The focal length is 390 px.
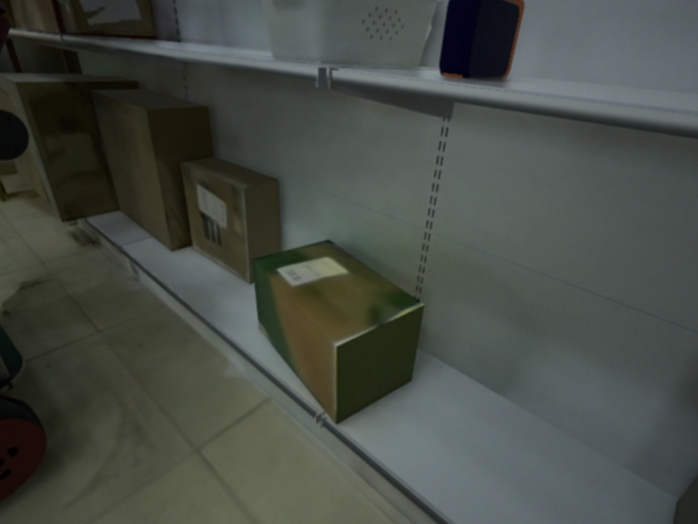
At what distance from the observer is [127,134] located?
115.9 centimetres

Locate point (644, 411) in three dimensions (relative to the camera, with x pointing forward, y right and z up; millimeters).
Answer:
(591, 457, -231)

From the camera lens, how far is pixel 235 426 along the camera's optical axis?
82.2cm

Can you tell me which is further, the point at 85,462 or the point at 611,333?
the point at 85,462

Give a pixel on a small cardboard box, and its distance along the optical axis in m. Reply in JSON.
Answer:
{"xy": [224, 233], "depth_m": 1.073}

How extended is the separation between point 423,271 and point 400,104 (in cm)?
36.6

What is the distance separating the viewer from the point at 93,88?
1278mm

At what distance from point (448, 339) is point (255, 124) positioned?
0.72 m

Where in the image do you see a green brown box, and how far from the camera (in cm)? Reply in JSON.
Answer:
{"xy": [322, 293], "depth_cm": 71.8}

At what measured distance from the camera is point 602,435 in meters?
0.65

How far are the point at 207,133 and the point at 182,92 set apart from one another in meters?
0.20

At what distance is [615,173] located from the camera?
51.5cm

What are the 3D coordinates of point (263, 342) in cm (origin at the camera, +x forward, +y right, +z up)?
(87.1, -19.0, -17.9)

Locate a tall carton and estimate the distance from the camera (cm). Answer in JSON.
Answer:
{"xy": [53, 102], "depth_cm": 122.1}

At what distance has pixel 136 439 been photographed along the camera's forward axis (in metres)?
0.79

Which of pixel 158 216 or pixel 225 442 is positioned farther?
pixel 158 216

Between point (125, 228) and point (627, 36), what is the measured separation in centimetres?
141.2

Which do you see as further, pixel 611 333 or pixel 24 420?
pixel 24 420

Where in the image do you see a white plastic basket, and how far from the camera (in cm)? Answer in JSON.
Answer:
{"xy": [400, 20], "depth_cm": 54.1}

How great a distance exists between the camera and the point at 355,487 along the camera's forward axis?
28.32 inches

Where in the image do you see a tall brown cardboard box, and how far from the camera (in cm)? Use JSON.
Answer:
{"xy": [127, 131], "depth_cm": 115.1}

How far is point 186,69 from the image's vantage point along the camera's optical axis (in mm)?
1164
